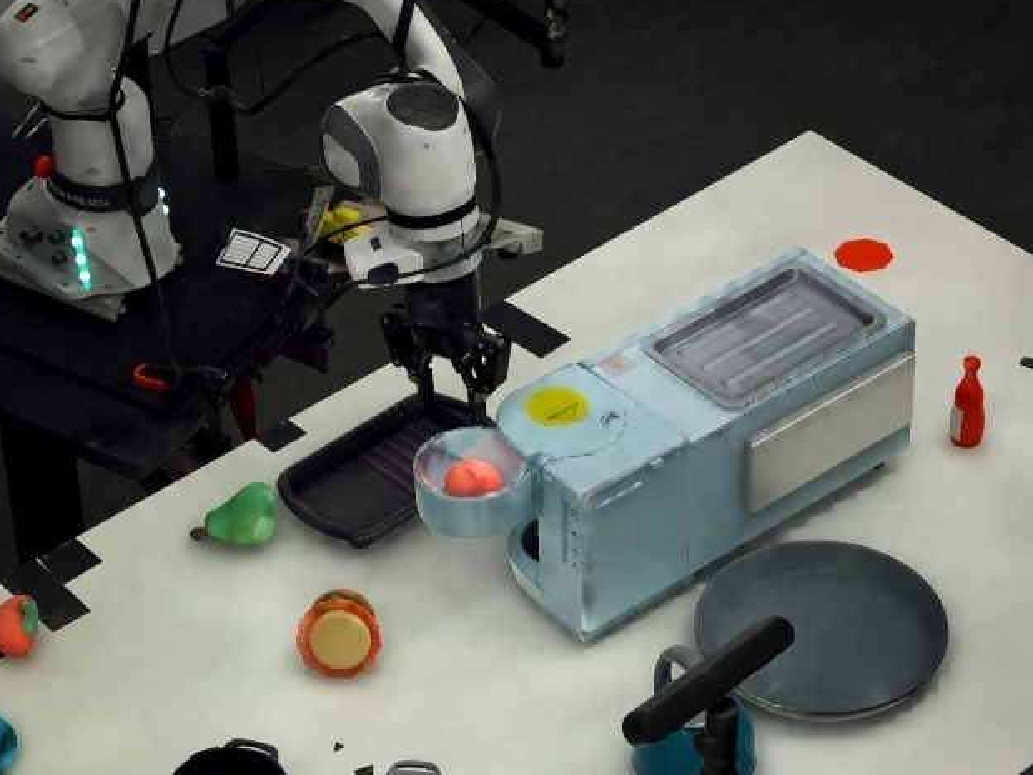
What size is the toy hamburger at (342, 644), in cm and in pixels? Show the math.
True span ≈ 8.6 cm
Edge pixels: (319, 597), (357, 673)
Span in the image = √((357 − 319)² + (673 − 597)²) = 85 px
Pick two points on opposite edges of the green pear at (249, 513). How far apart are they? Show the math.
True span ≈ 7.6 cm
Edge pixels: (207, 513), (276, 513)
Span in the image = 276 − 207 = 69 px
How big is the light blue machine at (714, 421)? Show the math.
True span ≈ 47.6 cm
Edge pixels: (507, 540), (903, 313)
Span in the image = √((903 − 507)² + (540 − 313)²) = 456 px
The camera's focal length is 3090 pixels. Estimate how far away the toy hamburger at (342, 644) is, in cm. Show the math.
Depth = focal length × true span / span in the image = 3090 × 8.6 / 85 = 312.6 cm
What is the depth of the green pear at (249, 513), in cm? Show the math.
Depth = focal length × true span / span in the image = 3090 × 7.6 / 69 = 340.3 cm
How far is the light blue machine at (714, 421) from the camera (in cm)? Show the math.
Depth = focal length × true span / span in the image = 3090 × 47.6 / 456 = 322.6 cm
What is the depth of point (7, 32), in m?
3.295
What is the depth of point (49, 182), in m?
3.509
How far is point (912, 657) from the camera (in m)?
3.114
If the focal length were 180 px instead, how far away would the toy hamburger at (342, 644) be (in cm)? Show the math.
Depth = focal length × true span / span in the image = 180 × 8.6 / 85 = 18.2 cm
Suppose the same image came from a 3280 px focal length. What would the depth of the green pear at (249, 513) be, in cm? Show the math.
Depth = focal length × true span / span in the image = 3280 × 7.6 / 69 = 361.3 cm
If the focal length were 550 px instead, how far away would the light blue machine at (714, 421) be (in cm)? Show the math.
Depth = focal length × true span / span in the image = 550 × 47.6 / 456 = 57.4 cm
